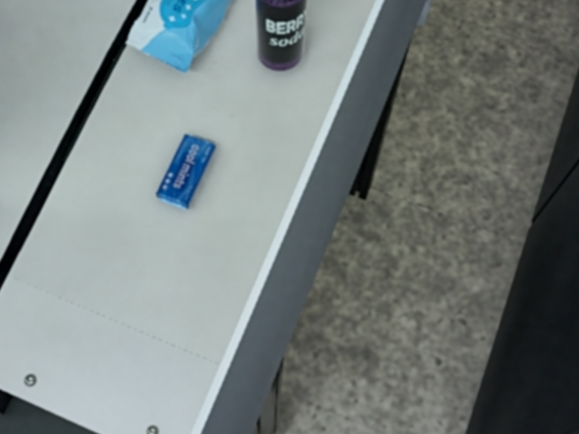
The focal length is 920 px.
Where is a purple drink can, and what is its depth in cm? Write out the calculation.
Pixel: (271, 18)
Opposite edges: (255, 13), (306, 13)
Apparent span = 306 - 255 = 51 px
Actual span ≈ 5.5 cm
Distance from the camera = focal length · actual span / apparent span = 920 · 5.5 / 51 = 99.2 cm
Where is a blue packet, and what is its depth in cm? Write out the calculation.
Pixel: (193, 169)
Opposite edges: (171, 203), (200, 138)
Apparent span = √((200 - 171)² + (203 - 138)²) = 71 px
Actual span ≈ 8.0 cm
Distance from the camera = focal length · actual span / apparent span = 920 · 8.0 / 71 = 103.7 cm
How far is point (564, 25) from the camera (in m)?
2.021
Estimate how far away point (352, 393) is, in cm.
172.5
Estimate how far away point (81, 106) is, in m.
1.087
